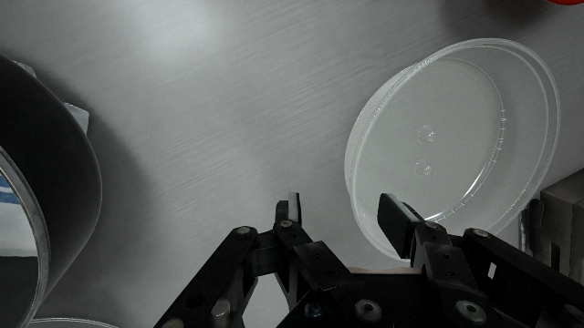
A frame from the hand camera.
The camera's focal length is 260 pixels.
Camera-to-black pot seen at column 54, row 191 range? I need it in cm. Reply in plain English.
The depth at the black pot seen at column 54, row 191 is 16.7 centimetres.
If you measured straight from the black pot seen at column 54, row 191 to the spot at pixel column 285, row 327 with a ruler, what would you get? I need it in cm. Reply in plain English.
A string stretched from the black pot seen at column 54, row 191 to the spot at pixel column 285, row 327 would measure 18.1 centimetres.
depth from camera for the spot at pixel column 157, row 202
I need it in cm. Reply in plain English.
From the viewpoint of this photo, the spot at pixel column 157, row 202 is 28.6 centimetres away.
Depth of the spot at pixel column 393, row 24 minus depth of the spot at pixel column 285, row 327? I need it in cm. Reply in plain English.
The depth gap between the spot at pixel column 285, row 327 and the farther spot at pixel column 393, row 24 is 20.9 centimetres.
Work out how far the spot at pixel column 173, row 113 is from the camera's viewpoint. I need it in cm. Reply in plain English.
The estimated depth of the spot at pixel column 173, row 113 from the camera is 25.9 centimetres.
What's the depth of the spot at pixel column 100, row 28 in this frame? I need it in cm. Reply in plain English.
The range from the camera to the spot at pixel column 100, row 28 is 22.4 centimetres.
